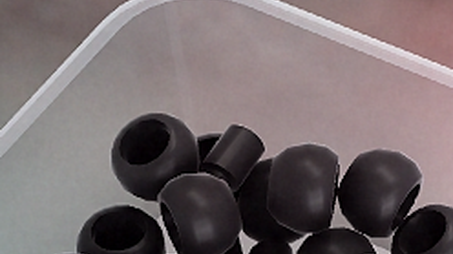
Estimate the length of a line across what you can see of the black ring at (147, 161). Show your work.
Physical span ~ 1.7 cm
Edges: (119, 180), (188, 128)
Span in pixels = sqrt((188 - 119)**2 + (180 - 128)**2) = 86 px
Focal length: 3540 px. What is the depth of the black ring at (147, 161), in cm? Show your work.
Distance from the camera = focal length * physical span / span in pixels = 3540 * 1.7 / 86 = 70.0 cm
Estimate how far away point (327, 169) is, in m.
0.687
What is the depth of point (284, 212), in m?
0.689
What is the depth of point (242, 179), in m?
0.703
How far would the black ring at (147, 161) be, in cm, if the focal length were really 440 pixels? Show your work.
Distance from the camera = focal length * physical span / span in pixels = 440 * 1.7 / 86 = 8.7 cm
